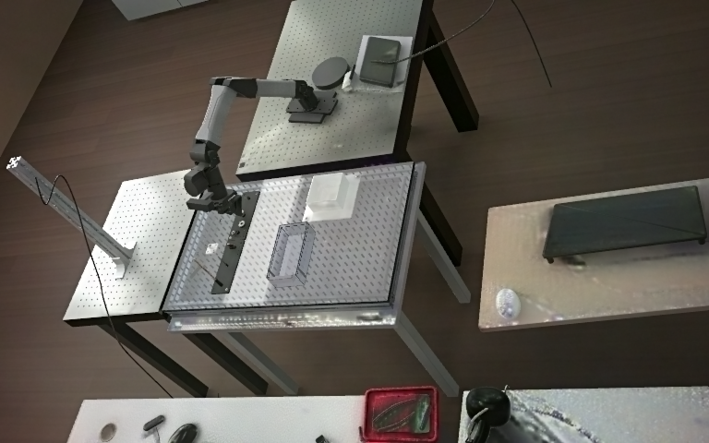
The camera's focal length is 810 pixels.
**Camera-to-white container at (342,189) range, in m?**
About 2.54 m

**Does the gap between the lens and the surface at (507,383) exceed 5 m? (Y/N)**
N

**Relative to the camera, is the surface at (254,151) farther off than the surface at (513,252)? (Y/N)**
Y

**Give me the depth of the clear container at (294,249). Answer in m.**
About 2.53 m

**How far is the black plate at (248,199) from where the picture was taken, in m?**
About 2.74 m

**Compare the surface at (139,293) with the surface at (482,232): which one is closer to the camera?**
The surface at (139,293)

